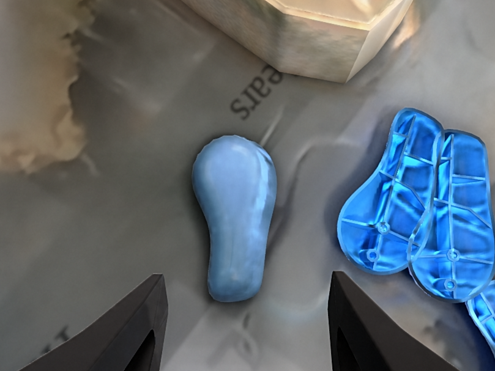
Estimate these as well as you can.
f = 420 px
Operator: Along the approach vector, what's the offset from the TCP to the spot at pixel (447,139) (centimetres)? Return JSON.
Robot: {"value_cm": 8.6}
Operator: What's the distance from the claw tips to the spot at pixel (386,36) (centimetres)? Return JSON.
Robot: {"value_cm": 13.4}
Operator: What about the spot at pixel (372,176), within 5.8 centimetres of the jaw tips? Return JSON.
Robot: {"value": false}
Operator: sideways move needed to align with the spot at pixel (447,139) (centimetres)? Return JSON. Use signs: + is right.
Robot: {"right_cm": 8.5}
